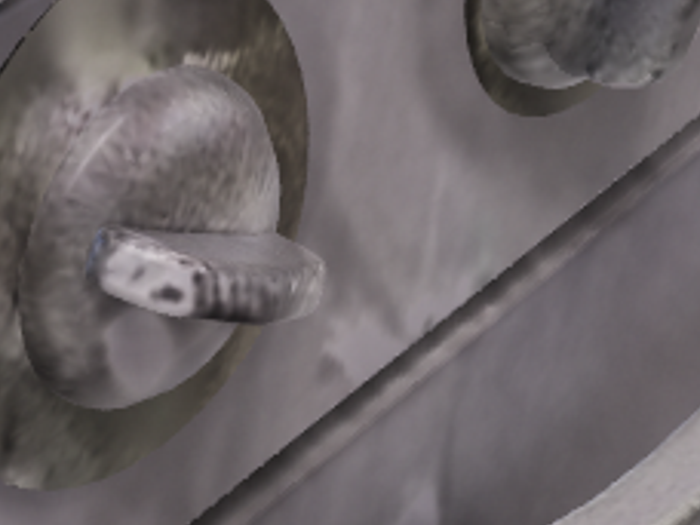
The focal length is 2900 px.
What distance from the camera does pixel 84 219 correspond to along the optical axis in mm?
265

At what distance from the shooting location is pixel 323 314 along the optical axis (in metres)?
0.31

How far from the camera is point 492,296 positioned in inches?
13.57

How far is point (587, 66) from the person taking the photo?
0.33 metres

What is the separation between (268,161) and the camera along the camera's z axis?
0.28 m

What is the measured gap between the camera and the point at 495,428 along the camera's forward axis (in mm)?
353

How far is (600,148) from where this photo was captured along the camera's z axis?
350 millimetres

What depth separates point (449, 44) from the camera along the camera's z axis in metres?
0.31

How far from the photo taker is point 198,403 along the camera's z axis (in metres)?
0.30

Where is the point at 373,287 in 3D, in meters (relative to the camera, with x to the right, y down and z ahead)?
(0.003, 0.003, 0.320)

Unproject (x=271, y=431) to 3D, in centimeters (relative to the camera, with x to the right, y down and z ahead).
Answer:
(-0.8, 1.8, 31.5)

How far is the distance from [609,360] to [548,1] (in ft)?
0.23

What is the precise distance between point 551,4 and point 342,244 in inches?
1.37

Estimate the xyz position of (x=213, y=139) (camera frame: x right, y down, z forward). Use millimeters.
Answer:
(-13, -12, 274)

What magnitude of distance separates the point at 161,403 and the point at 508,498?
81mm
